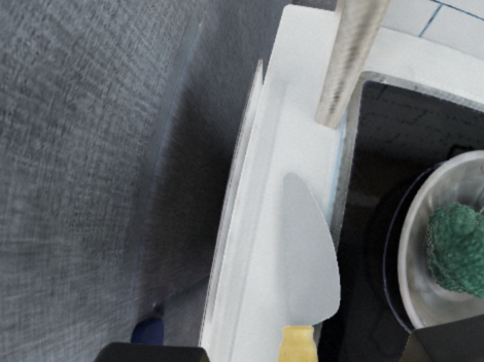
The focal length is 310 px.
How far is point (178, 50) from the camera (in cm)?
22.2
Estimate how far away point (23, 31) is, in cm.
7.7
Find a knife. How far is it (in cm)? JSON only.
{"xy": [314, 249], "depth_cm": 14.6}
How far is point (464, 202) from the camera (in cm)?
15.0
